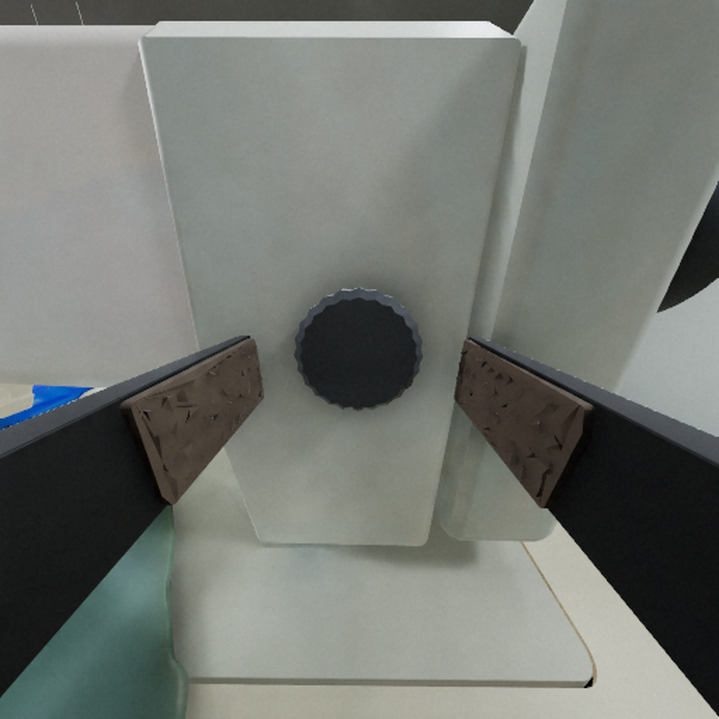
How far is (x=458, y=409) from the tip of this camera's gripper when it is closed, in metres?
0.06

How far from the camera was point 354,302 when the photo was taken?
0.240 feet

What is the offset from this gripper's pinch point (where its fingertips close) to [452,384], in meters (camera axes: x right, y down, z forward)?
(0.045, 0.008, 0.022)

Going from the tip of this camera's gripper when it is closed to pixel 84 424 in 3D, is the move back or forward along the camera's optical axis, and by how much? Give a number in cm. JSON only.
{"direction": "back", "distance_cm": 5.0}

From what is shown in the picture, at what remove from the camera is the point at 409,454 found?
11.9 cm

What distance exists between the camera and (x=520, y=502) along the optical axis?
0.11m

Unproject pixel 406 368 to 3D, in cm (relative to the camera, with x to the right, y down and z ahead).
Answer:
(1.8, 0.3, 8.1)

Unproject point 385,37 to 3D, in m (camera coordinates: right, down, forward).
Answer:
(0.008, -0.097, 0.064)

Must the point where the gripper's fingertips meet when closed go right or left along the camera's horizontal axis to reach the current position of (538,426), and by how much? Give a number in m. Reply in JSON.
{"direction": "right", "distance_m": 0.037}

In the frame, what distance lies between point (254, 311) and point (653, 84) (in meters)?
0.14

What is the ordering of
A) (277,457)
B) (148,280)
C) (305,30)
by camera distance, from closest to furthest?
(305,30) < (148,280) < (277,457)

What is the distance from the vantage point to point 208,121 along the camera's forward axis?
71 millimetres

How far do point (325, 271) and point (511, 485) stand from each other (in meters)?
0.14

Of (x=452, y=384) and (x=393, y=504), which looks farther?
(x=393, y=504)

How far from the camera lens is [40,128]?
7.5cm

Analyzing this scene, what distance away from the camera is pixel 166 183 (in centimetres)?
7.8

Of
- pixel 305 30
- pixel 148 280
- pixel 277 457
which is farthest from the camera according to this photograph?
pixel 277 457

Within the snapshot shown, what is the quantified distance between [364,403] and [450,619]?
5.53 inches

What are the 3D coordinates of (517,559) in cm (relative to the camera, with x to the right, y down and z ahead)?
(10.8, 13.7, 14.6)

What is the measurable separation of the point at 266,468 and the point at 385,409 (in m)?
0.08

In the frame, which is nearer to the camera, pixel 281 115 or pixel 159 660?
pixel 281 115

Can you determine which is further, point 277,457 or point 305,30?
point 277,457

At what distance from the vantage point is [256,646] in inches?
4.34

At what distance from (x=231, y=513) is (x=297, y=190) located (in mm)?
224

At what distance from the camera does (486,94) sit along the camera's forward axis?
6.8cm

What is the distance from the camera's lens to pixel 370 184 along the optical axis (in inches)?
3.03

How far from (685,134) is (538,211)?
0.04m
